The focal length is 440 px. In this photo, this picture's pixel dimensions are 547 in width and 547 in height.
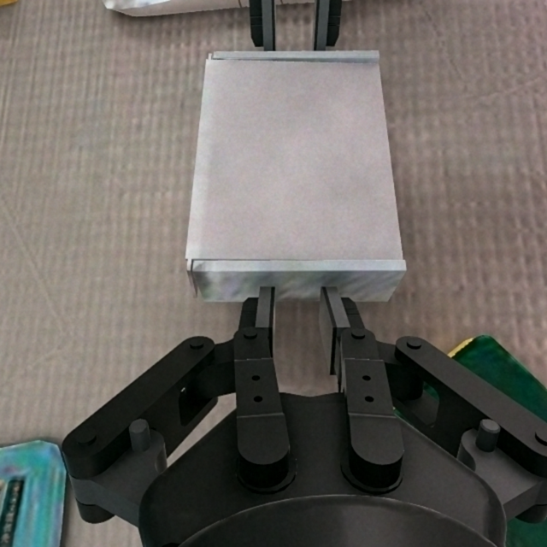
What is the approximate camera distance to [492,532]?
0.093 metres

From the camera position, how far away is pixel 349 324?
167mm

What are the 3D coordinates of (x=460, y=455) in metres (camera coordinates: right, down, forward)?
(0.052, 0.051, 0.124)

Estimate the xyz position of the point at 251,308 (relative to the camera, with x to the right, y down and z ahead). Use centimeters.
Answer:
(-0.9, 1.5, 18.6)

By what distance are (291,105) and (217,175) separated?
0.057 meters

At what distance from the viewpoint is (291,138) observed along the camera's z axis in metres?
0.220

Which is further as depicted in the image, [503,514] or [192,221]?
[192,221]

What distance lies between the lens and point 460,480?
0.104 meters

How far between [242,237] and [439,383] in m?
0.102

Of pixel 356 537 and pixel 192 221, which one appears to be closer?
pixel 356 537

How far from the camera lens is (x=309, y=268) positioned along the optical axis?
0.189m

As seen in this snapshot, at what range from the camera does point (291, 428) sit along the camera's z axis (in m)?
0.119

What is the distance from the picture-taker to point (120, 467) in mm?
115

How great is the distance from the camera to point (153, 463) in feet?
0.381

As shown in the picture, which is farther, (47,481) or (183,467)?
(47,481)

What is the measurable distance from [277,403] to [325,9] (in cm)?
21.0

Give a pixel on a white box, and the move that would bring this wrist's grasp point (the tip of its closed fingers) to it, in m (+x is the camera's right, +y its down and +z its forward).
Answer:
(321, 145), offset (0.013, -0.080, 0.022)

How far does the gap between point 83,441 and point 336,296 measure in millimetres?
111
